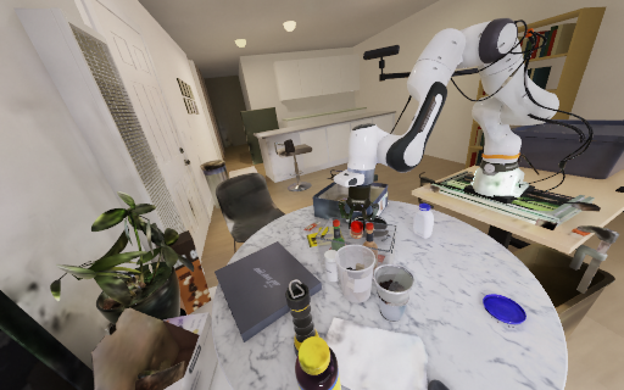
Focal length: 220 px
**Question:** How far from the camera would you say the dark grey box at (x=260, y=273) is?
**Answer:** roughly 763 millimeters

**Question:** What's the camera depth reading for the plant at (x=160, y=294)?
**Answer:** roughly 655 millimeters

**Question:** What's the z-distance of the translucent container at (x=356, y=282) from the camera?
**Answer:** roughly 596 millimeters

**Question:** Distance between the plant at (x=160, y=294) and the dark grey box at (x=260, y=273) please
**Answer:** roughly 299 millimeters

**Question:** Camera-to-point at (x=5, y=312) range?
**Answer:** roughly 387 millimeters

